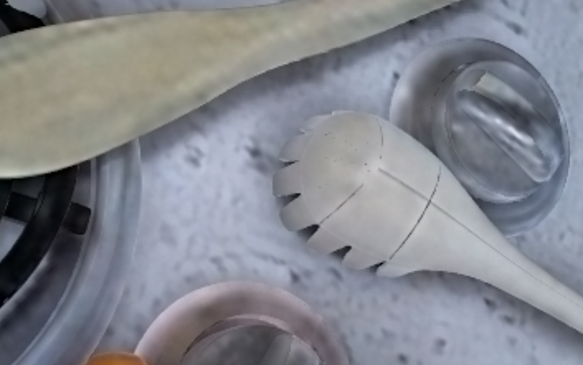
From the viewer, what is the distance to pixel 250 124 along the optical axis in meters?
0.278

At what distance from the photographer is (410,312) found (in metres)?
0.285

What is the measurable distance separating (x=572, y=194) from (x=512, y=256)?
0.157 ft

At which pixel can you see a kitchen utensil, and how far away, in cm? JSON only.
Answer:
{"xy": [354, 175], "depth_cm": 26.0}

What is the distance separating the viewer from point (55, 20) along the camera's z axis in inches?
9.81

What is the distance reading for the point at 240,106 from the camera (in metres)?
0.278

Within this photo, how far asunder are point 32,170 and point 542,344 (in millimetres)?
141

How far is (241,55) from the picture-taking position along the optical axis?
25.7 centimetres

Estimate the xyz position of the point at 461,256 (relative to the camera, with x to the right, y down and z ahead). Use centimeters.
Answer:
(3.9, 1.7, 27.0)

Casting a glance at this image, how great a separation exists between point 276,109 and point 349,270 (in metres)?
0.042

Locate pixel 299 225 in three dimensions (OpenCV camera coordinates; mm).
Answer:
(2, 10, 271)

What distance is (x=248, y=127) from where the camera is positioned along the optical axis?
27.8cm

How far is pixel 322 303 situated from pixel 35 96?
0.275ft

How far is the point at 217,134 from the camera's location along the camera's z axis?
0.274 m

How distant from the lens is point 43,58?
0.236 meters
